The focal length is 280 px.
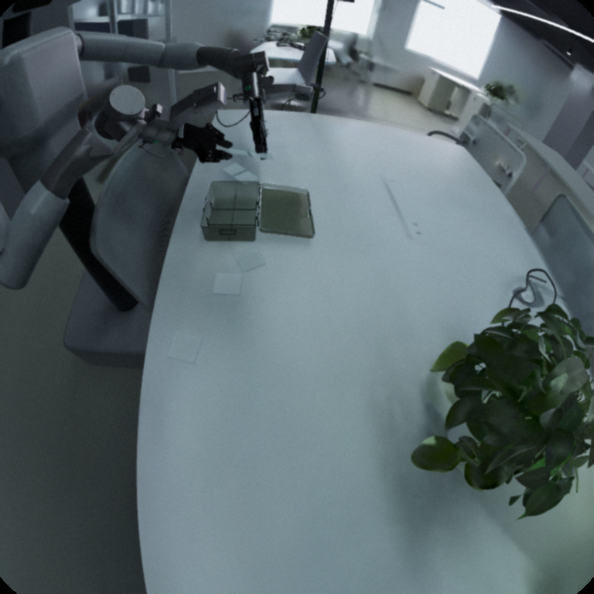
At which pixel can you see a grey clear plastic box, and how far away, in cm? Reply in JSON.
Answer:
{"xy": [231, 213], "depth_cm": 62.4}

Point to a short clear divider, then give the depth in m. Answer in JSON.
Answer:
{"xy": [247, 257], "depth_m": 0.560}

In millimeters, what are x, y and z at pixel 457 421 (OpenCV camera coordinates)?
(170, 132, 244)

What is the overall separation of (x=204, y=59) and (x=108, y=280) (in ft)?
2.452

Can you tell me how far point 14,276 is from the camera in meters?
0.303

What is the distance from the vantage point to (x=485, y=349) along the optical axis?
0.250 metres

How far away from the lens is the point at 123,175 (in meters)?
0.483

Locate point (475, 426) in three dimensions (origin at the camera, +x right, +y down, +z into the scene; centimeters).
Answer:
(20.9, 15.2, 26.0)

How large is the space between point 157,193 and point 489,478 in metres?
0.800

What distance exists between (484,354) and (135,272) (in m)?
0.567

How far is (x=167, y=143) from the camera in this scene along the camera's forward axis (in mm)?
429

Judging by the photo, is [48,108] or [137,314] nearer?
[48,108]

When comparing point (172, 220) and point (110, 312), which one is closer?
point (172, 220)

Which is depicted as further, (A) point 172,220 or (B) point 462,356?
(A) point 172,220

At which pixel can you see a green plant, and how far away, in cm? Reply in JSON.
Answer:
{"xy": [534, 408], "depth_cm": 18.7}

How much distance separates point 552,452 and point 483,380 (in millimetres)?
117

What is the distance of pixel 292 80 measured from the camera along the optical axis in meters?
0.983

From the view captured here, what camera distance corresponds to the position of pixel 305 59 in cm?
98.3

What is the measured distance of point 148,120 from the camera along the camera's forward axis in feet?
1.202

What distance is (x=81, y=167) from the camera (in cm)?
32.3
